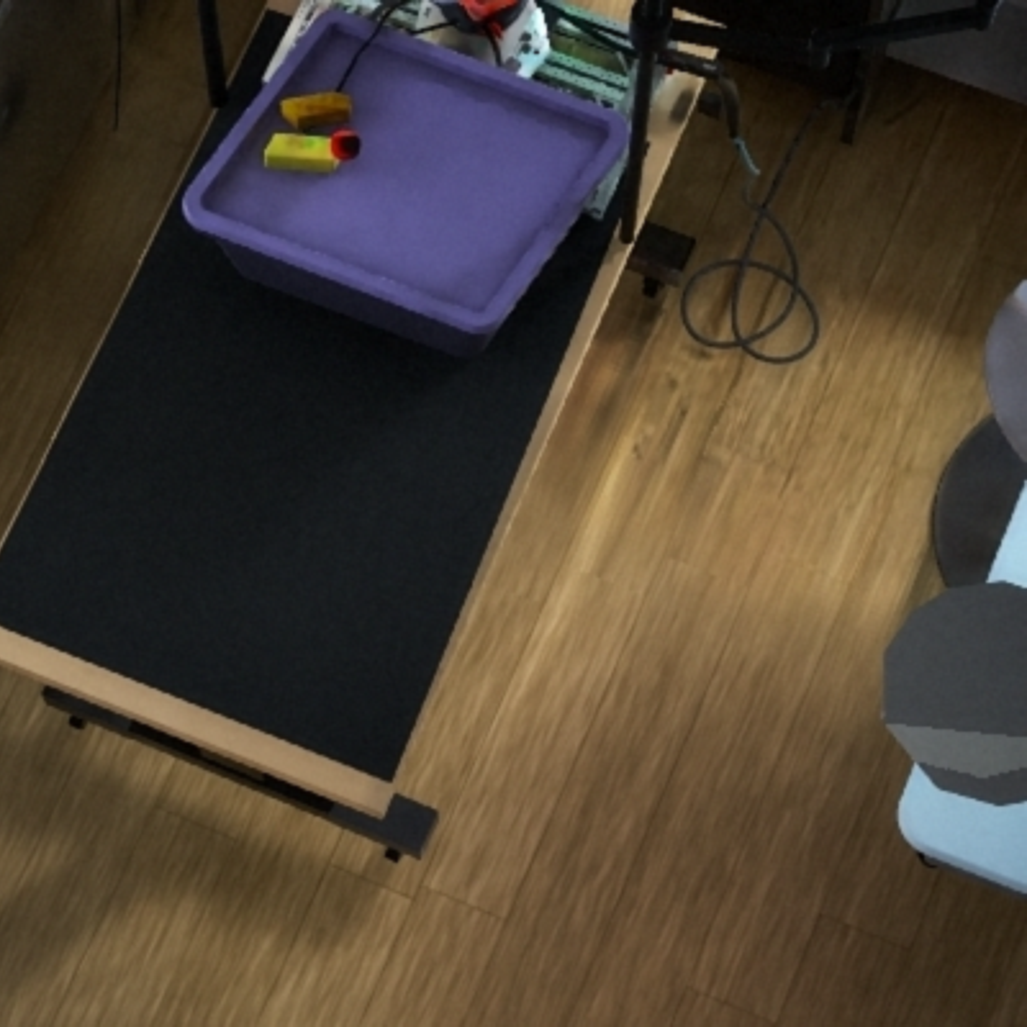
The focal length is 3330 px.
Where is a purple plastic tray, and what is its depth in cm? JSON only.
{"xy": [486, 175], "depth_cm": 429.1}
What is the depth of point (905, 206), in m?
5.269
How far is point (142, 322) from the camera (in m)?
4.451
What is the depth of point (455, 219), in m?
4.269
